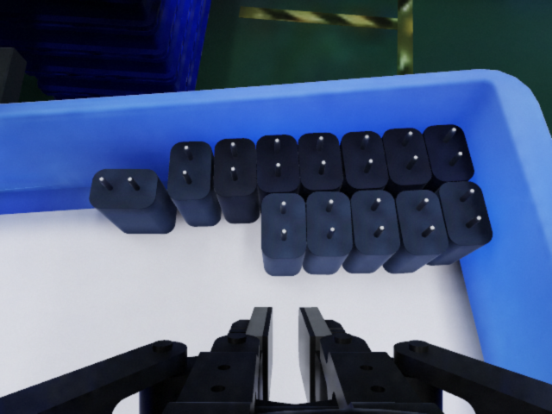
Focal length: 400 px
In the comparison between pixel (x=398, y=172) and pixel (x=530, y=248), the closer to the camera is pixel (x=530, y=248).
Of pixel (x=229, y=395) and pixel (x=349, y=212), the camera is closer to pixel (x=229, y=395).
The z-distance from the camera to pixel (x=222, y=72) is 1270 mm.
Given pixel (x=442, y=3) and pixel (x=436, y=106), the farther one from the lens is pixel (x=442, y=3).
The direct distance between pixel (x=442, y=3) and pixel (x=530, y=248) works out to 1428 mm.
